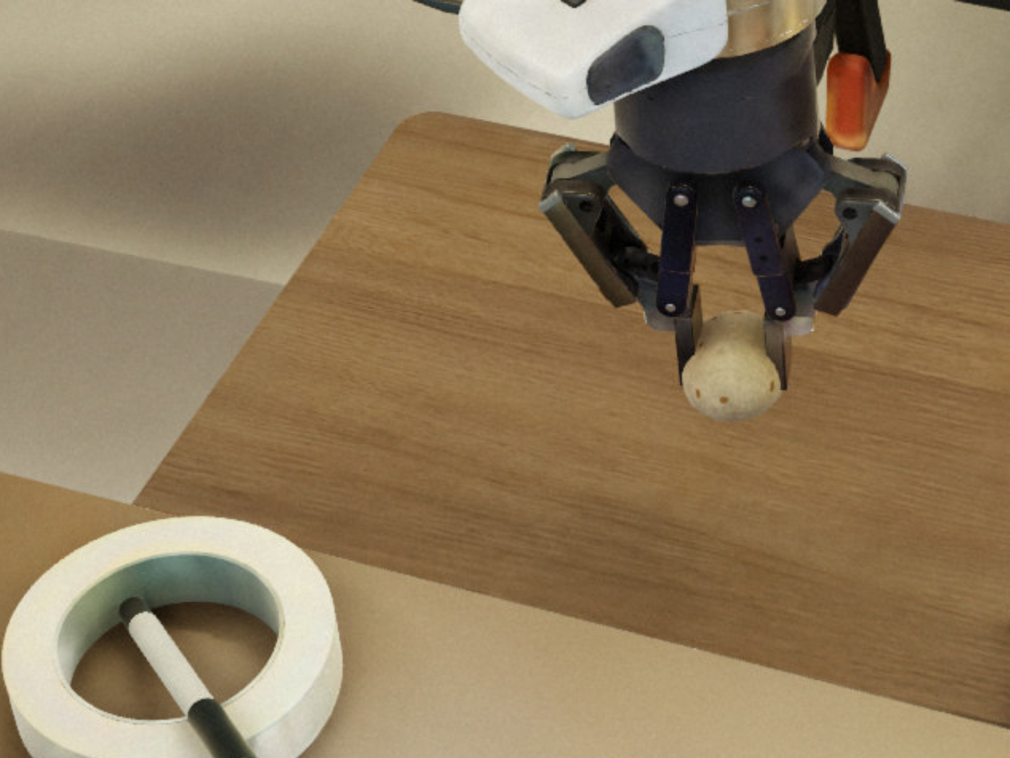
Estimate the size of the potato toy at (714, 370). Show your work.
Actual span ≈ 3.5 cm
Endpoints: (681, 380), (767, 356)
Span in the image = √((767 - 681)² + (380 - 356)²) = 89 px
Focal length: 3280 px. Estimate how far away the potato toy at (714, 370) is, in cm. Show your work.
Distance = focal length × actual span / span in the image = 3280 × 3.5 / 89 = 129.0 cm
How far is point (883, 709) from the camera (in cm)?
108.6
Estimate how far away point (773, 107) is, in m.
1.166
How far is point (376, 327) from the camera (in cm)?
144.4
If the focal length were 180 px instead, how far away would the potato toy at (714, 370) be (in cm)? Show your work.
Distance = focal length × actual span / span in the image = 180 × 3.5 / 89 = 7.1 cm
